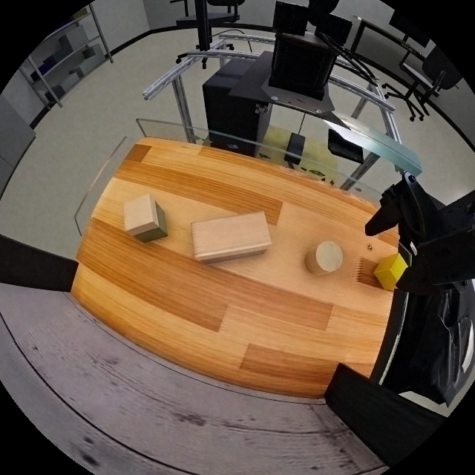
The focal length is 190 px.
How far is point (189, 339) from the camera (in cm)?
16.3
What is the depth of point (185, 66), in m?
0.332
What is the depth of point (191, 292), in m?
0.176
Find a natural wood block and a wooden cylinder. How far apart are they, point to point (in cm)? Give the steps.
Natural wood block: at (209, 242), depth ~ 14.5 cm
Wooden cylinder: at (329, 251), depth ~ 15.8 cm
Gap across the image ~ 10.4 cm
Depth gap = 15.8 - 14.5 = 1.3 cm
Total distance = sqrt(gap across the image**2 + depth gap**2) = sqrt(10.4**2 + 1.3**2) = 10.5 cm
